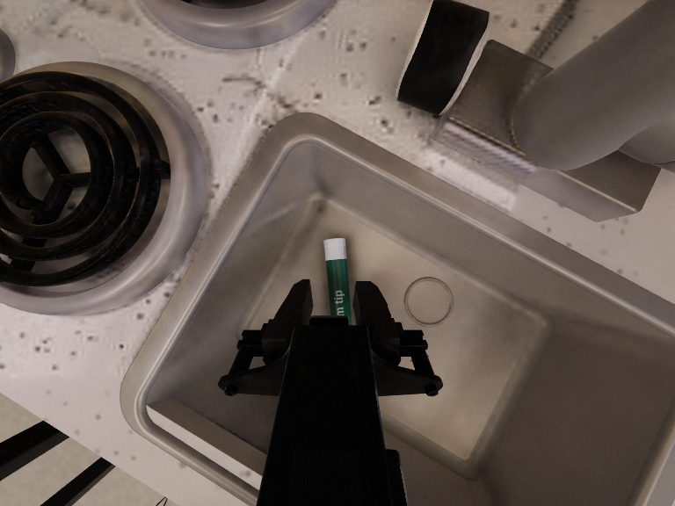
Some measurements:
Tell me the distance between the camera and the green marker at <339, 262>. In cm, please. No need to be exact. 16
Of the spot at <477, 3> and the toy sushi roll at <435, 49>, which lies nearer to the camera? toy sushi roll at <435, 49>
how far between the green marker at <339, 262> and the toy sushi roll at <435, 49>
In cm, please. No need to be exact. 12
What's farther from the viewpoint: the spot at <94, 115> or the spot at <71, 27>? spot at <71, 27>
